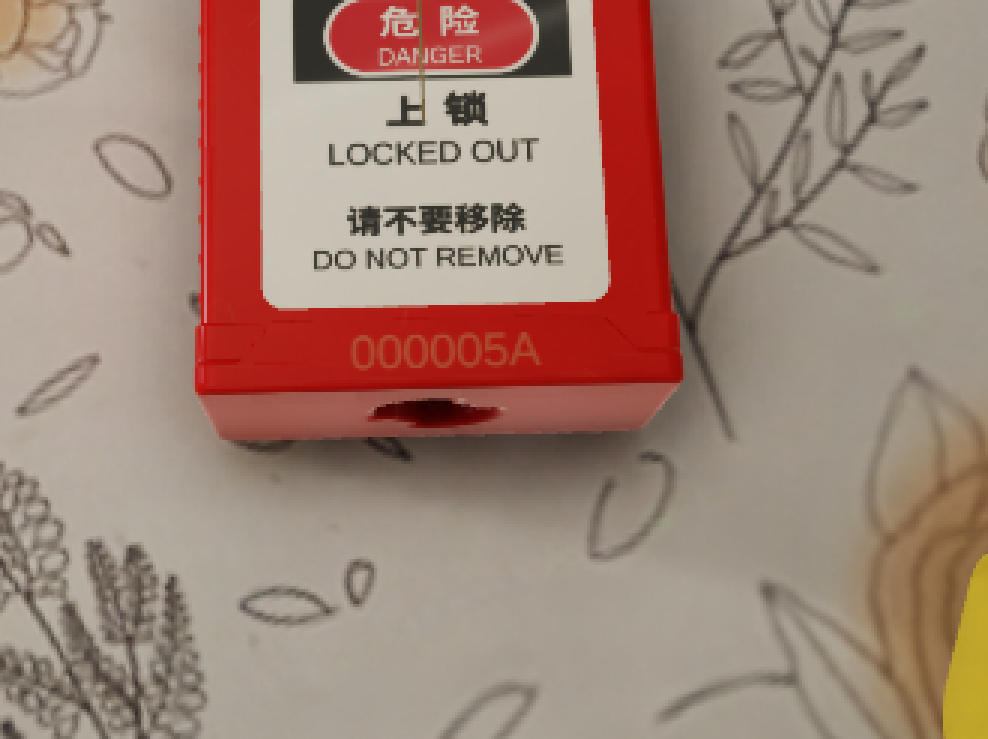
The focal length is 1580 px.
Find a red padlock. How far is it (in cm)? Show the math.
Pixel: (390, 178)
Edges: (201, 19), (651, 19)
Size in the image = 651 − 201 = 450 px
Physical size ≈ 3.7 cm
Depth = focal length × physical size / size in the image = 1580 × 3.7 / 450 = 13.0 cm
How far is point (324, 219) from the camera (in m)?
0.13
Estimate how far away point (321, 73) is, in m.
0.13
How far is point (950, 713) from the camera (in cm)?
9.4
